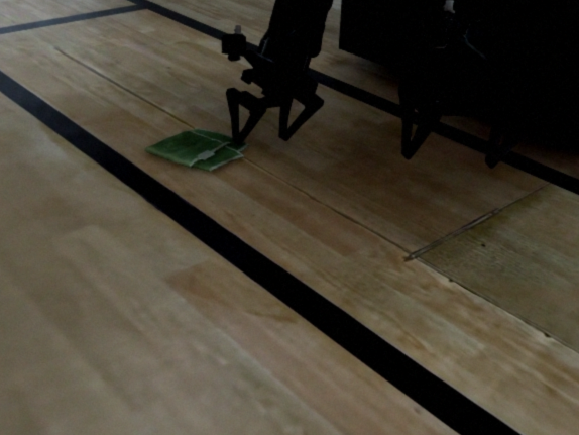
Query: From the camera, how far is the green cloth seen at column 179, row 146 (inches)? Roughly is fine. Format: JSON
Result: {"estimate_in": 41}
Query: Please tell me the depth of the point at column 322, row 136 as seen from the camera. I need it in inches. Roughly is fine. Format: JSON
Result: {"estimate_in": 43}
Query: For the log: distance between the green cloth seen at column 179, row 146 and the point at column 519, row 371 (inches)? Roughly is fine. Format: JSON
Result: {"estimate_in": 23}
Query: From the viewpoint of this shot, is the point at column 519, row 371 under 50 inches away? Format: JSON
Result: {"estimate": true}
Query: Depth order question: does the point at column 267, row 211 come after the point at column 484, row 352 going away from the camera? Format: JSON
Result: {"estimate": true}
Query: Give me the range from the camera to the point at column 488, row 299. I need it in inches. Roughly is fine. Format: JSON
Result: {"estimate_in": 30}
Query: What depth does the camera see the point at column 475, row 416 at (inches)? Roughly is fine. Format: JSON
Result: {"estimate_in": 24}
